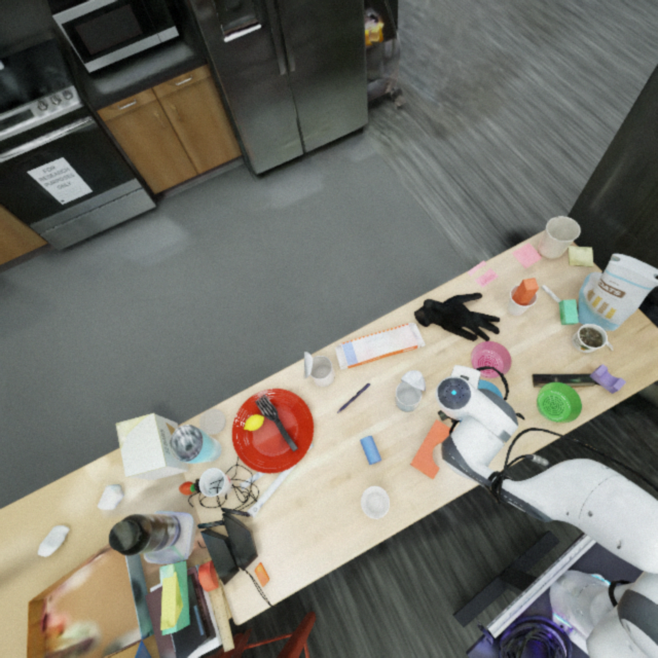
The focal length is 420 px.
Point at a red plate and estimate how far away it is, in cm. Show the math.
Location: (264, 442)
Opposite edges: (272, 388), (272, 473)
Apparent span = 473 - 388 = 85 px
True span ≈ 26.1 cm
Distance = focal length × true span / apparent span = 420 × 26.1 / 85 = 129.0 cm
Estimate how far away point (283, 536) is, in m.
1.200
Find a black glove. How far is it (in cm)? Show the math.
Location: (430, 312)
Opposite edges: (415, 316), (498, 316)
Apparent span = 498 - 415 = 83 px
True span ≈ 26.6 cm
Distance = focal length × true span / apparent span = 420 × 26.6 / 83 = 134.6 cm
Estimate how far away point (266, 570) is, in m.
1.171
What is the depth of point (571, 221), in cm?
136.7
